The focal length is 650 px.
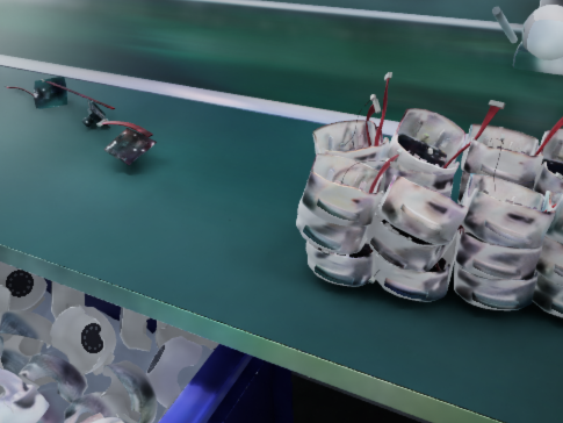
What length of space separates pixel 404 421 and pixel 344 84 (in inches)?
30.50

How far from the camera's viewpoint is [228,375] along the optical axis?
0.664 meters

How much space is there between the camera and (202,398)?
2.101ft

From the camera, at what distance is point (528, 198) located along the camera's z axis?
602 millimetres

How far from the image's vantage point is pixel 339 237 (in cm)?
59.2

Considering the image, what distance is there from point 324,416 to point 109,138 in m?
0.830

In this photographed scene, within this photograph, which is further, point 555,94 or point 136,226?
point 555,94

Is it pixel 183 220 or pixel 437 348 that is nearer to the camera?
pixel 437 348

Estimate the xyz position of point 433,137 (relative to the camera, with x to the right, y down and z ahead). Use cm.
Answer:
(16.1, -7.8, 69.8)

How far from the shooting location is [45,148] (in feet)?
2.930

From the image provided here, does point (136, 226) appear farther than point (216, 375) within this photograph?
Yes

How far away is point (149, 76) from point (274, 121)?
294mm

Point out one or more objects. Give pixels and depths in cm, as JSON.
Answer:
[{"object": "white housing", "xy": [427, 131], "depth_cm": 69.6}]

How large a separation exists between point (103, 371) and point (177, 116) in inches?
15.74

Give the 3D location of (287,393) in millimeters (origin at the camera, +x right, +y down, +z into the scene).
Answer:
(8, 244, 871)

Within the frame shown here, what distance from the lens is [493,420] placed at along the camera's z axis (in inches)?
19.39

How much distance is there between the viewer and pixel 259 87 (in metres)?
1.038

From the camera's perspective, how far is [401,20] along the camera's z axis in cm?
125.6
